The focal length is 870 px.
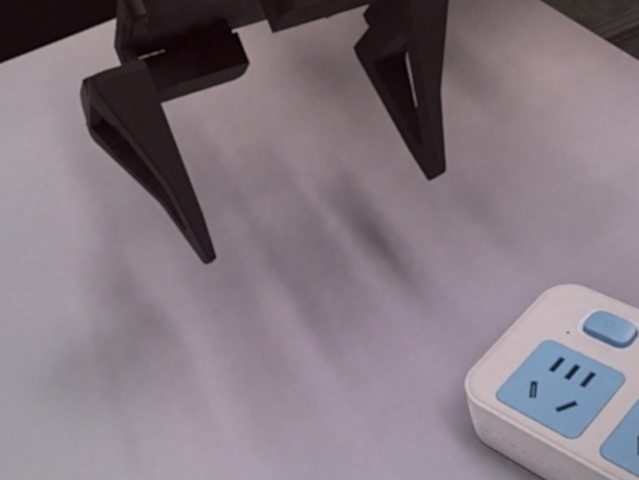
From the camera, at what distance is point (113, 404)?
1.295ft

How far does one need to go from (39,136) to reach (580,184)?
36.9 cm

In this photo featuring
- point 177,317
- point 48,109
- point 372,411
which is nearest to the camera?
point 372,411

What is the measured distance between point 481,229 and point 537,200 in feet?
0.11

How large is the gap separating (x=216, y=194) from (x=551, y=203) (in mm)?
188

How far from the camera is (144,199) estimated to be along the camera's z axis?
0.51 metres

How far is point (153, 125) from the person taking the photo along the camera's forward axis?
0.31 m

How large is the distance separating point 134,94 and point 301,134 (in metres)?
0.23

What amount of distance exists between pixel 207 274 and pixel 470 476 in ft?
0.60

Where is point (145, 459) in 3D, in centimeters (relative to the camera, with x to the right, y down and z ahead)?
(-7.3, 9.3, 36.6)

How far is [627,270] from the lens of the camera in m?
0.38

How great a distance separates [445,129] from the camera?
496 millimetres

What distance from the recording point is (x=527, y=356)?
324 mm

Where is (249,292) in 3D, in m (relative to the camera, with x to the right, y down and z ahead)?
(-0.035, 0.026, 0.431)

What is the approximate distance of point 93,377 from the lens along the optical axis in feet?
1.35

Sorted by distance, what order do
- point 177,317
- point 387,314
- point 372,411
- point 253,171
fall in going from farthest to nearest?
point 253,171, point 177,317, point 387,314, point 372,411

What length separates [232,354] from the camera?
1.315 ft

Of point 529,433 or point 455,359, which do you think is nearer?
point 529,433

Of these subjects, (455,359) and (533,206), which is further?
(533,206)

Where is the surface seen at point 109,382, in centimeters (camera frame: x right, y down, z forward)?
(-9.9, 6.7, 40.6)

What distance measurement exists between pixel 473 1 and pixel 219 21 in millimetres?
287

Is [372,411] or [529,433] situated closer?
[529,433]

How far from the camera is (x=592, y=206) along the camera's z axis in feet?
1.38
